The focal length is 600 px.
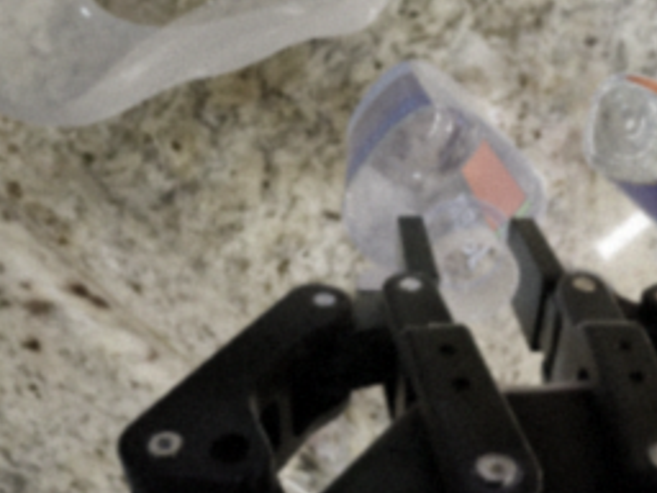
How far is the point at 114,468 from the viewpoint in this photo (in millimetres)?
302

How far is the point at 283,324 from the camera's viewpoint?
111 millimetres

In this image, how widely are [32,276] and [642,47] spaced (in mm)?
348

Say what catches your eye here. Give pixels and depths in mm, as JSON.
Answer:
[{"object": "blue capped water bottle", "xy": [630, 121], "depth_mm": 261}]

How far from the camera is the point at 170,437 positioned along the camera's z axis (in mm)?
83

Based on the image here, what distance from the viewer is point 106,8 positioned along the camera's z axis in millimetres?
309

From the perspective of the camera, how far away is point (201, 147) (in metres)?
0.343

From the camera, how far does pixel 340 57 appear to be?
31.7 centimetres

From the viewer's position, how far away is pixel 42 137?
33.7 centimetres

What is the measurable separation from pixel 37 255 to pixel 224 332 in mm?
131

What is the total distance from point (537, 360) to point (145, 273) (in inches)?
10.54

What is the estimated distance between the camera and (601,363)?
0.301ft

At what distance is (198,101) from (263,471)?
28.4 cm

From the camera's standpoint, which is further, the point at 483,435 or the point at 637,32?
the point at 637,32

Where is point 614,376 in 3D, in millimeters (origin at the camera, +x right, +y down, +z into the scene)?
(46, 21, 88)

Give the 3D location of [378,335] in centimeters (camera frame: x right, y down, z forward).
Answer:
(1.0, 1.8, 12.1)
